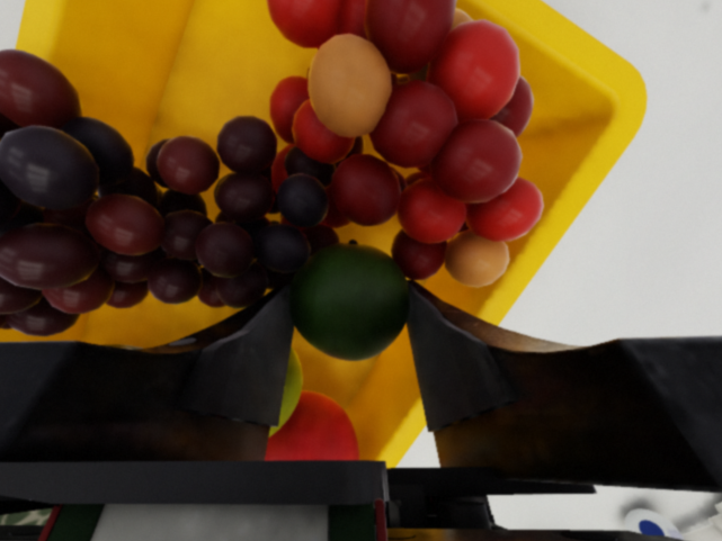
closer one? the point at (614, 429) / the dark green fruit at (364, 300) point at (614, 429)
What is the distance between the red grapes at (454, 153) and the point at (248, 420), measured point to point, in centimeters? 10.6
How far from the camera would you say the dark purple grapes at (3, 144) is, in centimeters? 6.1
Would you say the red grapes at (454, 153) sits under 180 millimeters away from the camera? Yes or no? Yes.
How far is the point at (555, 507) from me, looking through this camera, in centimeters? 27.4
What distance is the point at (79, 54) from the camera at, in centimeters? 10.6
